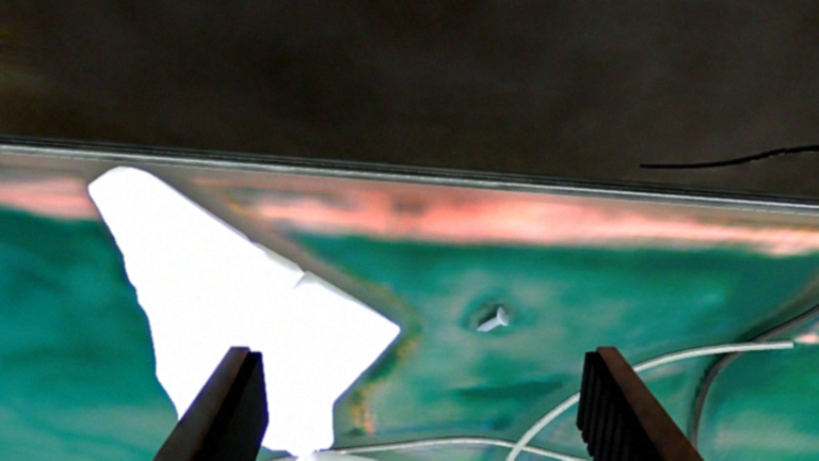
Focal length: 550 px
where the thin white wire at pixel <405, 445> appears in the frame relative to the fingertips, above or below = below
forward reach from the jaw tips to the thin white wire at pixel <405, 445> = 5.7 centimeters
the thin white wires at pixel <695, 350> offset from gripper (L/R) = right: 9.4 centimeters
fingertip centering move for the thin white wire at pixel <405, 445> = left: 0.5 centimeters / down: 8.0 centimeters
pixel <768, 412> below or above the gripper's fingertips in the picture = below
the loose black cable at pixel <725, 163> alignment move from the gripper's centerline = right: 15.6 centimeters / up: 1.5 centimeters
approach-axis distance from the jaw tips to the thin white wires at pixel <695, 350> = 4.0 centimeters
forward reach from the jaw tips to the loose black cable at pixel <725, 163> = 14.9 centimeters
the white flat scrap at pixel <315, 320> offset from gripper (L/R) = left: 3.3 centimeters
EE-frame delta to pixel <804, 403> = right: 14.4 centimeters / down: 5.2 centimeters / forward: 4.8 centimeters
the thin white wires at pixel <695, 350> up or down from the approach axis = down
